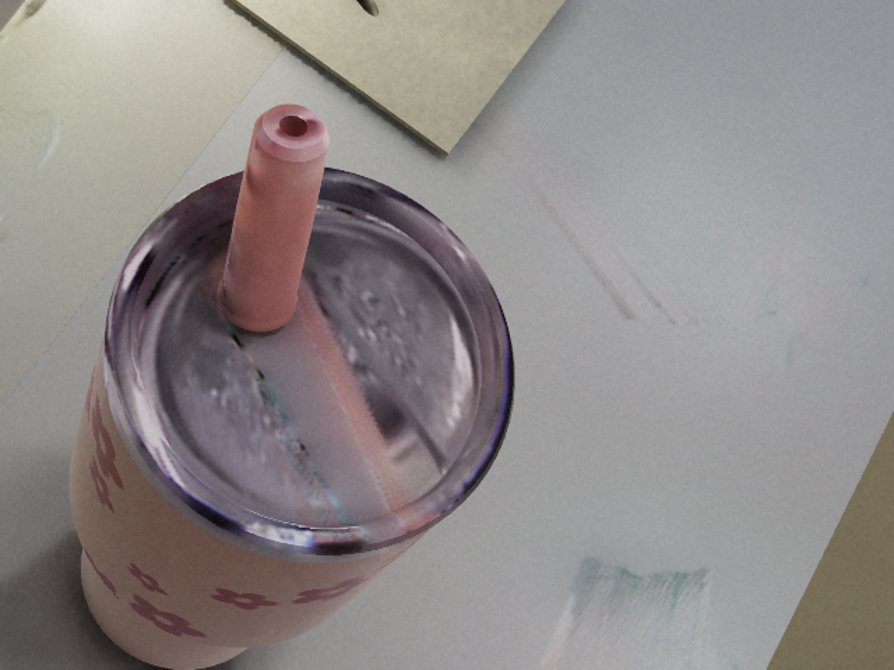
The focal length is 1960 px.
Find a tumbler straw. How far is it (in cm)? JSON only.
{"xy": [280, 256], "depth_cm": 42.0}
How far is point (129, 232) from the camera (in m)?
0.640
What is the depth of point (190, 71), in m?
0.670
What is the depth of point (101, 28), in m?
0.666
